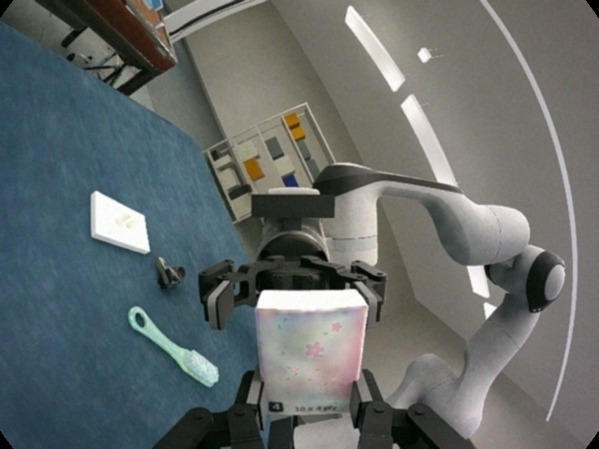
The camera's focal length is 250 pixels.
The white rectangular plate at (123, 230) closer than 14 centimeters to the lens? Write 1 for yes and 0 for no.
0
How far away does point (271, 258) sit from the point where this was shot? In centimeters, please.
21.3 centimeters.
In terms of depth, which comes first from the camera: point (284, 215) or the small rectangular pack at (312, 341)?
It's the small rectangular pack at (312, 341).
What is the true 3D distance from the white rectangular plate at (123, 230) to the small rectangular pack at (312, 341)? In centimeters, please.
roughly 27.8 centimeters
Is point (441, 211) more remote from the camera than point (354, 345)? Write 1 for yes and 0 for no.
1
